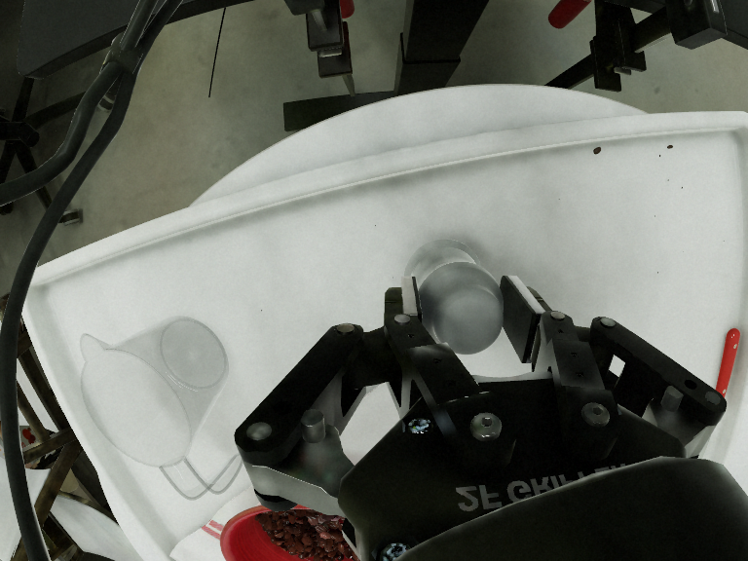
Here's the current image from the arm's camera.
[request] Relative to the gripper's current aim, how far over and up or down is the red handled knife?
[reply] Right 28.5cm and down 6.6cm.
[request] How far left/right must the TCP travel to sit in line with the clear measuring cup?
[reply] Left 19.1cm.
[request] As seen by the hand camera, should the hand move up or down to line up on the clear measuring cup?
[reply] Down.
